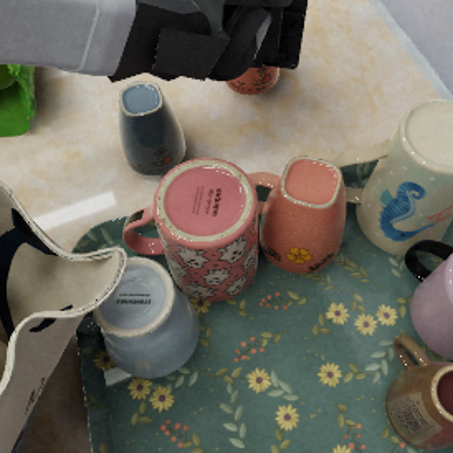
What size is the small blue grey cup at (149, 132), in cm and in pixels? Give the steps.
Real span ≈ 10.2 cm
Edges: (132, 81), (163, 173)
Span in the image = √((163 - 132)² + (173 - 81)²) = 97 px
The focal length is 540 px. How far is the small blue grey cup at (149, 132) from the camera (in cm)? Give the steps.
Distance from the camera = focal length · real span / span in the image = 540 · 10.2 / 97 = 56.8 cm
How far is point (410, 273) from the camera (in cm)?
53.4
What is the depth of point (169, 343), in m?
0.450
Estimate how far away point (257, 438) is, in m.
0.465
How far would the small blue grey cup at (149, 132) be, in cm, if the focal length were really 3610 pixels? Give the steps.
Distance from the camera = focal length · real span / span in the image = 3610 · 10.2 / 97 = 379.6 cm
